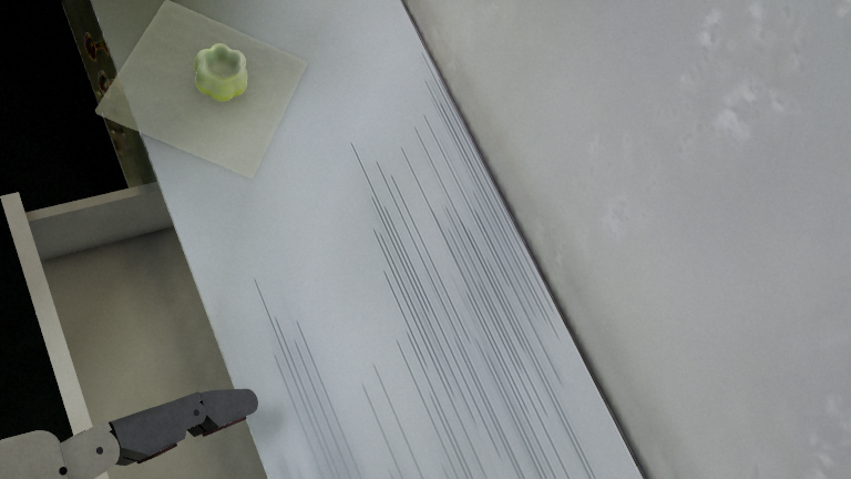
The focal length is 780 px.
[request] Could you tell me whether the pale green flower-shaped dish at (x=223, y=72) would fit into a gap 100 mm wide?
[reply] yes
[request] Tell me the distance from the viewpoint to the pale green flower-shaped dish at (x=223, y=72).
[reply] Somewhere near 795 mm.
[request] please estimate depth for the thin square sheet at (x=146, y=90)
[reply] Estimated at 775 mm.
